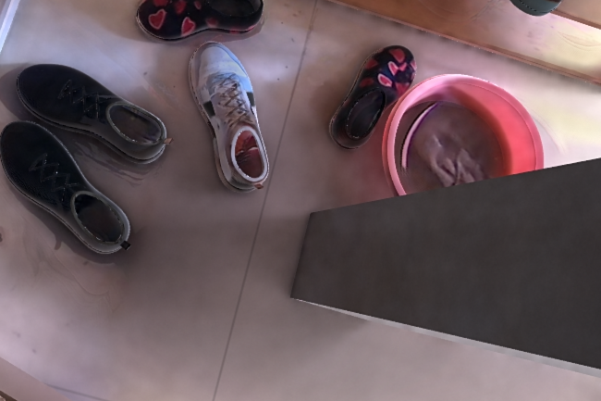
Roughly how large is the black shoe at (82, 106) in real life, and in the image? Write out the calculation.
Actual size ≈ 25.4 cm
Endpoints: (18, 74), (164, 147)
Size in the image = √((164 - 18)² + (147 - 74)²) = 163 px
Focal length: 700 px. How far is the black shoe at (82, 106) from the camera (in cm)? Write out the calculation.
Depth = focal length × actual size / size in the image = 700 × 25.4 / 163 = 109.1 cm
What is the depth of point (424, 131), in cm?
116.8
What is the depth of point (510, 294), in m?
0.540
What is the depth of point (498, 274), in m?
0.564
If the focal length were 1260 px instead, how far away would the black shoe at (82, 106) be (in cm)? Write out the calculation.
Depth = focal length × actual size / size in the image = 1260 × 25.4 / 163 = 196.3 cm
